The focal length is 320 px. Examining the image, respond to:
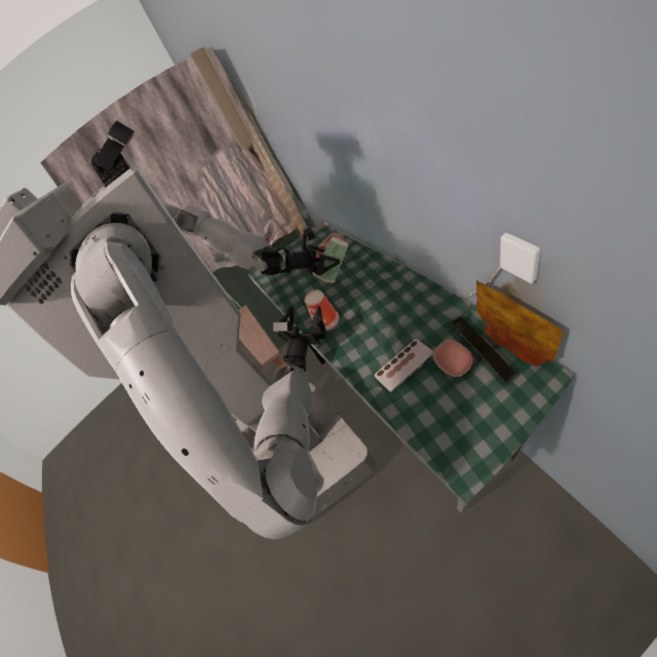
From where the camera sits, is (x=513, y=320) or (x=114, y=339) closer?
(x=114, y=339)

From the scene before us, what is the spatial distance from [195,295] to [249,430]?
726 mm

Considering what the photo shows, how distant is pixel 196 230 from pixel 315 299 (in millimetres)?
526

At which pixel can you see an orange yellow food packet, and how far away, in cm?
(502, 316), 71.5 cm

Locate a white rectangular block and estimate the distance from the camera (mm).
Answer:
(417, 350), 844 mm

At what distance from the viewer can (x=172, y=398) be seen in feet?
1.204

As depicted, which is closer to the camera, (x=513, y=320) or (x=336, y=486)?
(x=513, y=320)

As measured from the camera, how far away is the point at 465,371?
2.416 ft

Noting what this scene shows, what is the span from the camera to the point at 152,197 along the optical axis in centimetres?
51.2

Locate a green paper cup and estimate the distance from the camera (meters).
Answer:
[333,249], 1.026 meters

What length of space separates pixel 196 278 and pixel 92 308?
278 mm

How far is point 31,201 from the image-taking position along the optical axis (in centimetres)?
42.7

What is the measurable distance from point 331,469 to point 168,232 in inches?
41.53

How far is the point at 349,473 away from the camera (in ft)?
3.951

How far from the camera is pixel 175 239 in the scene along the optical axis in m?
0.579

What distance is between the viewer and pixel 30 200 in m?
0.425

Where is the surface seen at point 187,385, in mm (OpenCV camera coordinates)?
(-180, 73, 384)

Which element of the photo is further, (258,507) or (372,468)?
(372,468)

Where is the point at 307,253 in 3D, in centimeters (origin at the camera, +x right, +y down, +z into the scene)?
(-6.7, -24.2, 101.9)

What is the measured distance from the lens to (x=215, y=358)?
77.9 centimetres
